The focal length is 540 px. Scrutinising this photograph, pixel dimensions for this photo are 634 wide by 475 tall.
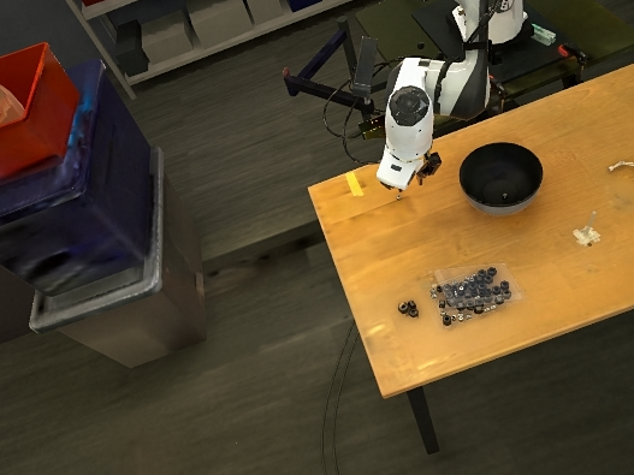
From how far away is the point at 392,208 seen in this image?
131.8 cm

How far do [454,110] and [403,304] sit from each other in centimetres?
42.1

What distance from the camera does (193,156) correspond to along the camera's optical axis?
2770 mm

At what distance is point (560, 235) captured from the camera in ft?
3.821

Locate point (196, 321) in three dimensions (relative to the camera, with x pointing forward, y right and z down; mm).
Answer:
(2039, -457, 319)

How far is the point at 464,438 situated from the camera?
1677 mm

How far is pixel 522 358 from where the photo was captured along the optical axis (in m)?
1.770

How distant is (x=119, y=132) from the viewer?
178.3cm

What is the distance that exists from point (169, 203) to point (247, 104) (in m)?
1.052

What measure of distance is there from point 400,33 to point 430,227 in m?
0.756

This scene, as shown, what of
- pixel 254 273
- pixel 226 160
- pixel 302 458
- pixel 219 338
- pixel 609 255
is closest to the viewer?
pixel 609 255

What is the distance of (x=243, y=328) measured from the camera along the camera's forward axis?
210.0 centimetres

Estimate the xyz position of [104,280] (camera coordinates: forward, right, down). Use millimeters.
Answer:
(1745, -694, 141)

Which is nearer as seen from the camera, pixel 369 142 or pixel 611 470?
pixel 611 470

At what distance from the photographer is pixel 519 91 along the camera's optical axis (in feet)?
4.630

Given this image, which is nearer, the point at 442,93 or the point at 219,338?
the point at 442,93

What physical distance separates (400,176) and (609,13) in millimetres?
952

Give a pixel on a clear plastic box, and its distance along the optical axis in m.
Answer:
(485,289), 1.078 m
